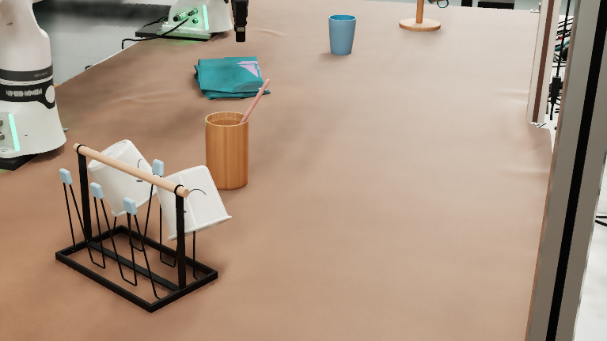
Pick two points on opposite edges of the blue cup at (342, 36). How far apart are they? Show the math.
Actual span ≈ 12.5 cm
Opposite edges: (342, 14), (342, 55)
Span in the image = 55 − 14 = 41 px
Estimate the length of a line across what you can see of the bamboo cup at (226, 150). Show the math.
Actual span ≈ 14.9 cm
Opposite edges: (226, 111), (226, 190)
Span in the image = 190 − 111 = 79 px
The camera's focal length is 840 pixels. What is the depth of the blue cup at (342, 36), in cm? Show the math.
Distance = focal length × actual span ÷ span in the image = 840 × 12.5 ÷ 41 = 256.1 cm
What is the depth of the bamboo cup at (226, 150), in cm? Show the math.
Distance = focal length × actual span ÷ span in the image = 840 × 14.9 ÷ 79 = 158.4 cm
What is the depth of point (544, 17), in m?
1.806
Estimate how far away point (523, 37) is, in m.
2.621
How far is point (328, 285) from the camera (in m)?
1.242
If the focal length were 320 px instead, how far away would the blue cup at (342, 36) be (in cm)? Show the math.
Distance = focal length × actual span ÷ span in the image = 320 × 12.5 ÷ 41 = 97.6 cm
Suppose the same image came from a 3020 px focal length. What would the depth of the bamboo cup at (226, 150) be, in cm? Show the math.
Distance = focal length × actual span ÷ span in the image = 3020 × 14.9 ÷ 79 = 569.6 cm
